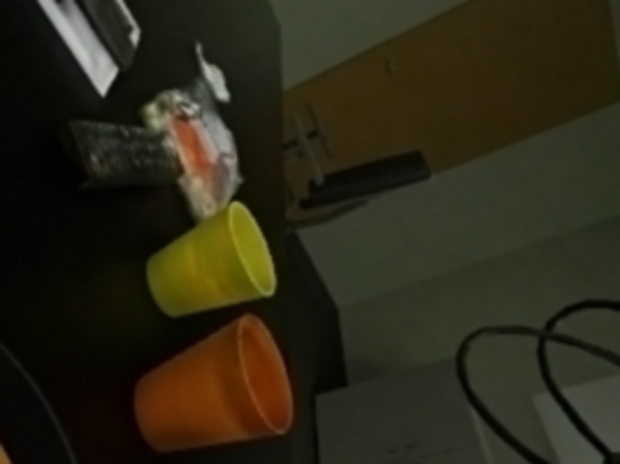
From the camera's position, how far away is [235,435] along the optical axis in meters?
0.354

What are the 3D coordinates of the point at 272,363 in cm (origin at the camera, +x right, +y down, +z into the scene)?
(-3.0, 9.4, 41.2)

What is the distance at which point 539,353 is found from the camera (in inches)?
14.75

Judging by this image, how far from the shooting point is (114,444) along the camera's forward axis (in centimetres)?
33.4

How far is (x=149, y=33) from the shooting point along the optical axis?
68.6 centimetres

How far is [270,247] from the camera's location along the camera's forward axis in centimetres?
84.3

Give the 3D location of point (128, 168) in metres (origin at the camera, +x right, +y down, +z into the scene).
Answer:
(-0.146, -0.049, 0.454)

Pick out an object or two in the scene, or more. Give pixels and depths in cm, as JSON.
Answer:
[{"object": "orange cup", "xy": [207, 374], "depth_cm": 34.9}, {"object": "black remote control", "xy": [89, 142], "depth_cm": 41.0}, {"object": "yellow cup", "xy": [196, 279], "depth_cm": 43.6}]

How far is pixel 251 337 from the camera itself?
40.6cm

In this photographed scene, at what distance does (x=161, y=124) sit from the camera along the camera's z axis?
0.562m

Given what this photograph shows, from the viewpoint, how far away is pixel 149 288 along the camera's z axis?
44.8 centimetres

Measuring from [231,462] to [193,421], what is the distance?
0.469 ft
